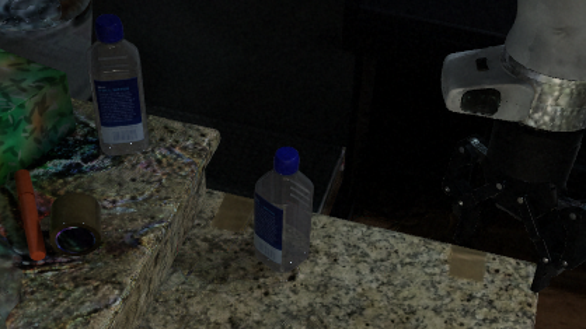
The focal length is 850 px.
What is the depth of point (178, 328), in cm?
104.1
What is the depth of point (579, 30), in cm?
61.7
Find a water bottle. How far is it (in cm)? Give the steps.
Position in the image: (124, 102)
Edges: (92, 99), (144, 92)
Size in pixels = √((144 - 92)² + (99 - 92)²) = 52 px
Real size ≈ 6.1 cm
Depth = focal length × real size / size in pixels = 850 × 6.1 / 52 = 99.7 cm
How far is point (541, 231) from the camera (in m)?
0.739
